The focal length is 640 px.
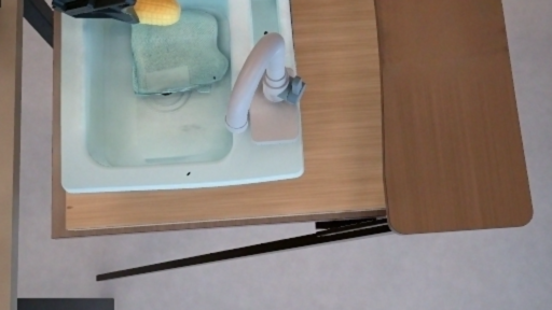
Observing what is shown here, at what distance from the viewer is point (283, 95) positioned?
0.662 metres

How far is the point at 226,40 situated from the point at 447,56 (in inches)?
10.31

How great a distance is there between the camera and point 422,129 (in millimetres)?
679

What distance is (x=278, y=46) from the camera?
53.6cm

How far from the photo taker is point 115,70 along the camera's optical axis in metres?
0.771

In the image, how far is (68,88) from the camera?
27.76 inches

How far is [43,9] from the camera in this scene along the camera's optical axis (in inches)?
44.44

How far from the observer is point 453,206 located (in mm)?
660

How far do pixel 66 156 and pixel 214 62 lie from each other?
202 millimetres

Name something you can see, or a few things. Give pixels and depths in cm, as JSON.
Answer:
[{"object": "faucet spout", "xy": [272, 50], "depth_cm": 52.5}, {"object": "teal cloth", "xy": [199, 60], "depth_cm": 76.2}]

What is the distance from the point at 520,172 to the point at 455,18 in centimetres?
18.2

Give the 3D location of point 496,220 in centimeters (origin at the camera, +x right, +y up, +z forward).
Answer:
(22.6, -6.7, 65.7)

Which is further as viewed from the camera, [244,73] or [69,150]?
[69,150]

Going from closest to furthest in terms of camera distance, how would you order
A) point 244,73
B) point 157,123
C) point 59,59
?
point 244,73
point 157,123
point 59,59

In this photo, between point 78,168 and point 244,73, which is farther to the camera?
point 78,168

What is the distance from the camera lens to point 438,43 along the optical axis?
2.295ft

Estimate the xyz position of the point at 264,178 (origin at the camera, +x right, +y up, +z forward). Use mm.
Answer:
(-12, -25, 682)

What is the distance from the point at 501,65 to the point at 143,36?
1.354 feet
